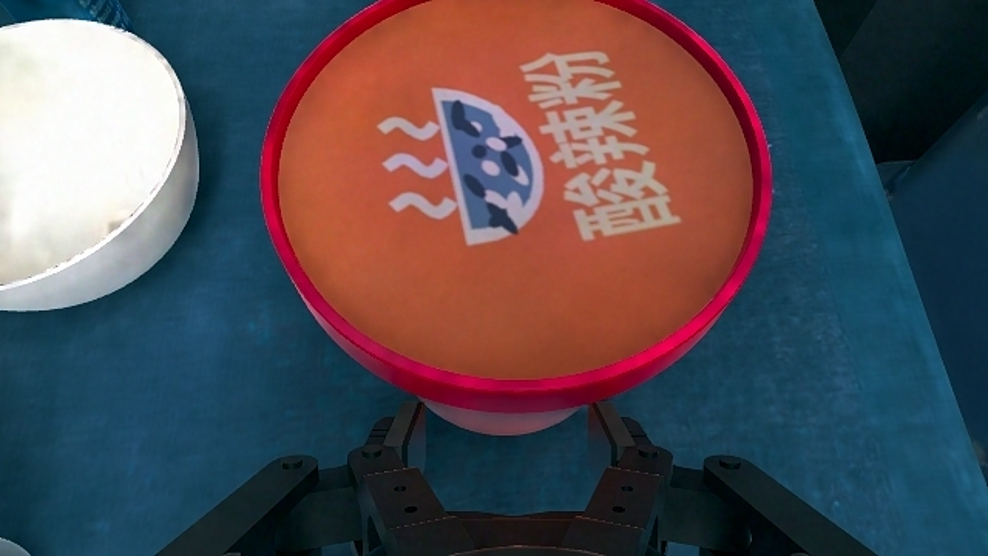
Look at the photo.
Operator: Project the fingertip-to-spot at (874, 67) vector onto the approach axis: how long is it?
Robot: The spot at (874, 67) is 27.7 centimeters ahead.
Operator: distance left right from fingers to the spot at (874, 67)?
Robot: 26.3 centimeters to the right or so.
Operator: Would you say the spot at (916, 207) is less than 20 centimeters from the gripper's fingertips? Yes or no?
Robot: no
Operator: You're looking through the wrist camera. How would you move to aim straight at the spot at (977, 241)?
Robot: 27.7 centimeters to the right and 4.3 centimeters up in the gripper frame.
